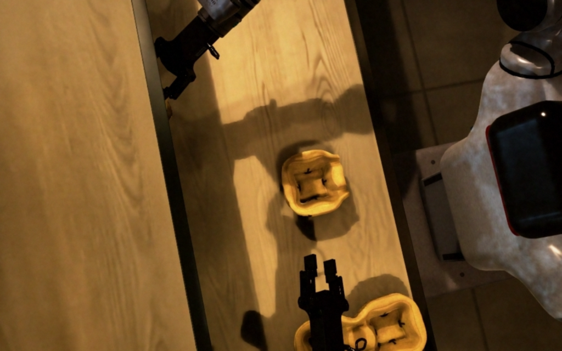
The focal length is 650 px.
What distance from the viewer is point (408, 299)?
43.16 inches

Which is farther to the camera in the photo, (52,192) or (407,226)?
(407,226)

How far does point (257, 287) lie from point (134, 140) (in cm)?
39.9

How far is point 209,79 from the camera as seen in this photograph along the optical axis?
119.5cm

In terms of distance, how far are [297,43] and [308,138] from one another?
7.24 inches

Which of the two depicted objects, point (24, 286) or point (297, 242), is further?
point (297, 242)

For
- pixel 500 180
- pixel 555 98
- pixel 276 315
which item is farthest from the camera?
pixel 276 315

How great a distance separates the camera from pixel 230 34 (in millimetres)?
1212

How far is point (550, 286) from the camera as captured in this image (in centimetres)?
81.6

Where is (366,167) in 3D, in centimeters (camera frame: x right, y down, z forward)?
(15.8, -1.5, 119.7)

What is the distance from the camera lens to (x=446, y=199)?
5.073ft

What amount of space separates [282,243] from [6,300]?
491mm

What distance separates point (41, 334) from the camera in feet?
2.68

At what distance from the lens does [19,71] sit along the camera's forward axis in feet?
2.85

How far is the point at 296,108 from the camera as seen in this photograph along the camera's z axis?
1.20m

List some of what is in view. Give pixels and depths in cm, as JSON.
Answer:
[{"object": "tan cup carrier", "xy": [307, 183], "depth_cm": 116.9}]

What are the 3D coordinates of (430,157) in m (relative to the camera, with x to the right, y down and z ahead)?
(0.402, -0.048, 1.746)

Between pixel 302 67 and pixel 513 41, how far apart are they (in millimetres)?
453
